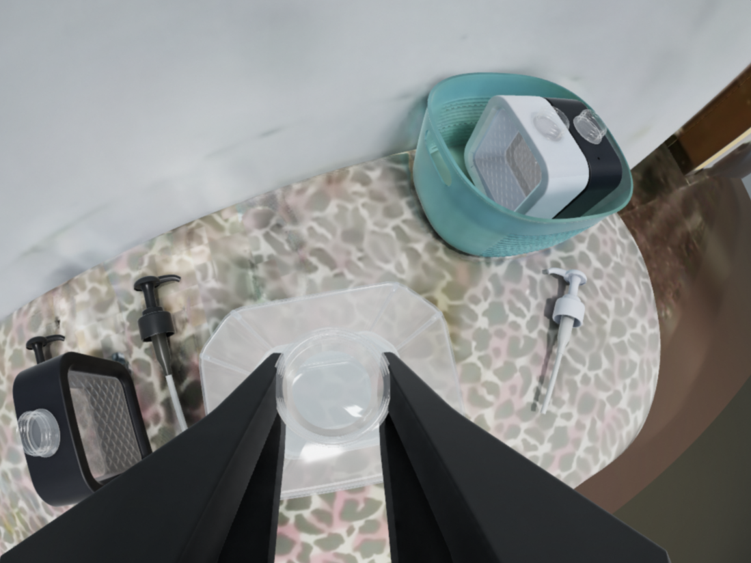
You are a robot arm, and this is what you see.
Operator: What is the distance that the fingertips are from the black square dispenser located at (72,458)?
Robot: ~7.4 in.
